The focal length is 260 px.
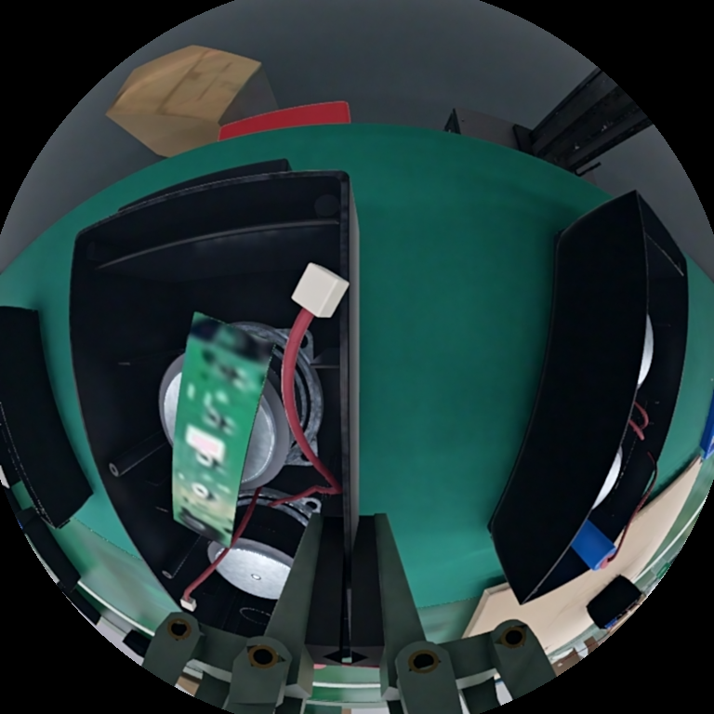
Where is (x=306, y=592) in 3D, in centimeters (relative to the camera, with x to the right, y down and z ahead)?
(-1.3, 5.9, 4.5)

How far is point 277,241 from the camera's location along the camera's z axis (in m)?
0.061

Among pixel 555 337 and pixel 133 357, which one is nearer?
pixel 133 357

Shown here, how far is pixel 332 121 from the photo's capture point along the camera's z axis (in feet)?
1.234

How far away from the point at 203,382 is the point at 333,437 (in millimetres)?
66

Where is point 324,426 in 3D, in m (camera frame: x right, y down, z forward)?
(-0.014, 0.031, 0.112)

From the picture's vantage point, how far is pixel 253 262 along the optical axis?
0.082 m

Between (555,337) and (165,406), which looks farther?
(555,337)

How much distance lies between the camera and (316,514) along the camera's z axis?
7.8cm

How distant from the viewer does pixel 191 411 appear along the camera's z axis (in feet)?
0.214

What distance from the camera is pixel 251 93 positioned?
41.9cm

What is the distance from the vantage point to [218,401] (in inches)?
2.54

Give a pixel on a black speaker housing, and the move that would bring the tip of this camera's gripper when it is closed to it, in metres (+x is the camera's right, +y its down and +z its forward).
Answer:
(629, 339), offset (0.114, -0.073, -0.015)

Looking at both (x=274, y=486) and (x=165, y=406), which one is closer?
(x=165, y=406)

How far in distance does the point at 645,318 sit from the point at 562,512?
9.4 centimetres

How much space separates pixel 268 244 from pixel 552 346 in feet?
0.482

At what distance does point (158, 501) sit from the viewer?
7.9 centimetres

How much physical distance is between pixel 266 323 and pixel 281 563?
10.6cm

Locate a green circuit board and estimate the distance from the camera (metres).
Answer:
(199,469), 0.068 metres
